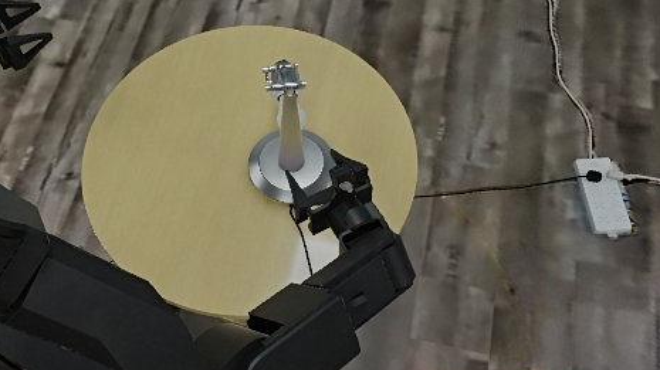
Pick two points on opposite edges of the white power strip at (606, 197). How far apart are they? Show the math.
Actual size ≈ 22.3 cm
Edges: (595, 158), (616, 232)
Apparent size = √((616 − 595)² + (232 − 158)²) = 77 px
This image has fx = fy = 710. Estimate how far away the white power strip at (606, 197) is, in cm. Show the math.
Distance = focal length × actual size / apparent size = 710 × 22.3 / 77 = 205.6 cm
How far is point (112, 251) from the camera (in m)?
1.225
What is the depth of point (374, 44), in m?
2.313
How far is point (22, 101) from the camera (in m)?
2.299
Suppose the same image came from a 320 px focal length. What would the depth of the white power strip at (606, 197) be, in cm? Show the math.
Distance = focal length × actual size / apparent size = 320 × 22.3 / 77 = 92.7 cm
